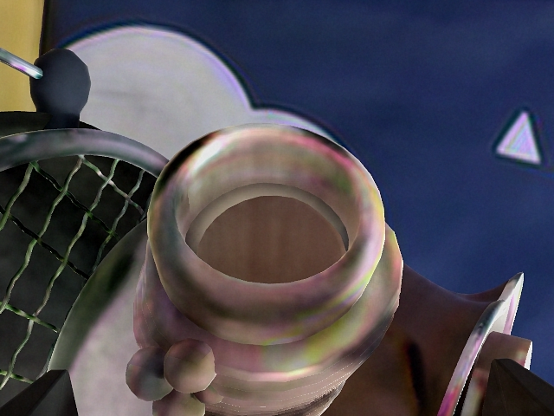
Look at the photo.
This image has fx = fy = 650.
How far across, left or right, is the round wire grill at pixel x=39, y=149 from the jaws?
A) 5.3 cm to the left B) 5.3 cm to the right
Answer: A)
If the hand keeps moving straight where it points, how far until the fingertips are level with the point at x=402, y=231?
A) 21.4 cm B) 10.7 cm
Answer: A)
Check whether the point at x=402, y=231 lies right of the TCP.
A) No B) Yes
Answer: B)
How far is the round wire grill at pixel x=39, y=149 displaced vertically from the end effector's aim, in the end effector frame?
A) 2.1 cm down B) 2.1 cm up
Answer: B)
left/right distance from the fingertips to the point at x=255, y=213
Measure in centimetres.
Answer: 0.4 cm to the left
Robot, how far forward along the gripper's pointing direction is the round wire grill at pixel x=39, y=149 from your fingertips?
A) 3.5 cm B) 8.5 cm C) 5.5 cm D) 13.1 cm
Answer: C)
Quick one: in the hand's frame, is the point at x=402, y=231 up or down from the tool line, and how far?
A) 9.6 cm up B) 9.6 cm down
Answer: B)
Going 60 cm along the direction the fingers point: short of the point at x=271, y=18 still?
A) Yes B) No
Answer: B)
